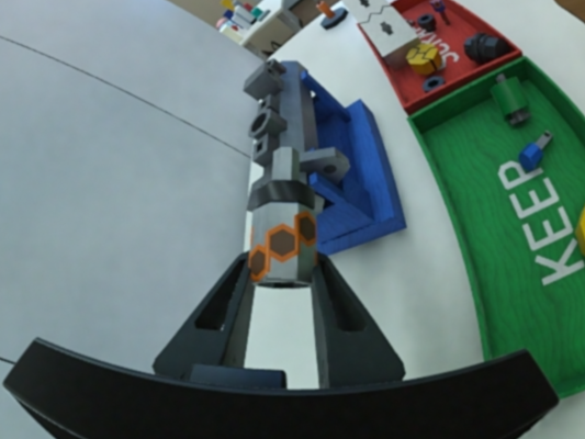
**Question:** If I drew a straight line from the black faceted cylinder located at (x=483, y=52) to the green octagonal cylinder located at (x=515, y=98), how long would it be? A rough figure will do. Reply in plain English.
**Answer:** Around 7 centimeters.

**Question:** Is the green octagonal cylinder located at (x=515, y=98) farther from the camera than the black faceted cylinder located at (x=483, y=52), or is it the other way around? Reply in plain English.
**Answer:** That's the black faceted cylinder.

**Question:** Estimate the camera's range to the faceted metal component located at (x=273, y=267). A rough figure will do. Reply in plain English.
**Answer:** 9 centimeters from the camera.

